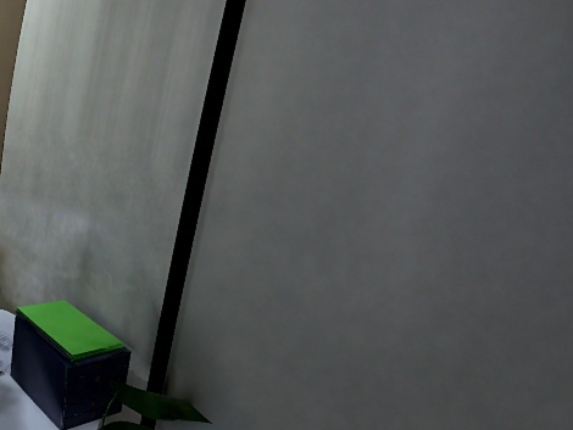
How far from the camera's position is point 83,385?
1.592m

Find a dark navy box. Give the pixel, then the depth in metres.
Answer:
[48, 374], 1.590 metres

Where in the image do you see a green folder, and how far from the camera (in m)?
(65, 322), 1.755 m

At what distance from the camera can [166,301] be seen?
5.480ft

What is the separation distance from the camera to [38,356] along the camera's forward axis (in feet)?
5.337

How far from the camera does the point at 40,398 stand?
1.632 metres

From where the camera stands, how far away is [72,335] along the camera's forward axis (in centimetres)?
167.7
